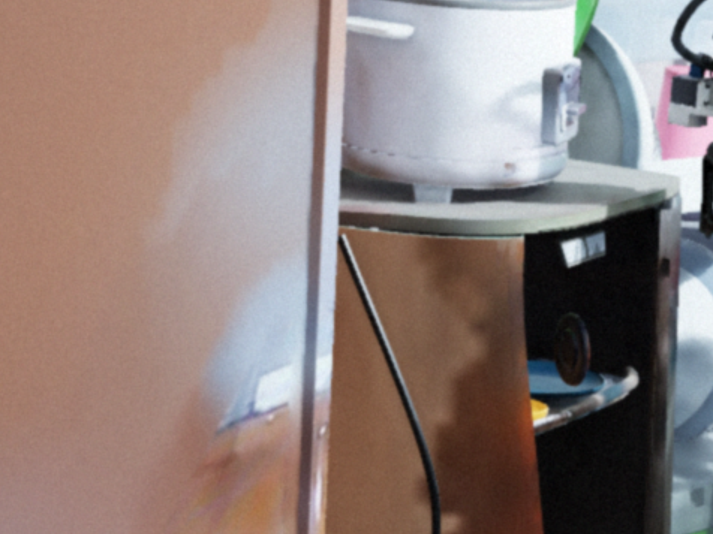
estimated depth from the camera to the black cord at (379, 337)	2.8 m.
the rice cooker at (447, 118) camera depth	2.9 m.
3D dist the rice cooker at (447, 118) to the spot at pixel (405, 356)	0.2 m.
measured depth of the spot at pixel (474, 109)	2.9 m.
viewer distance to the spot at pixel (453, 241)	2.8 m.
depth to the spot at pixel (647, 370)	3.2 m.
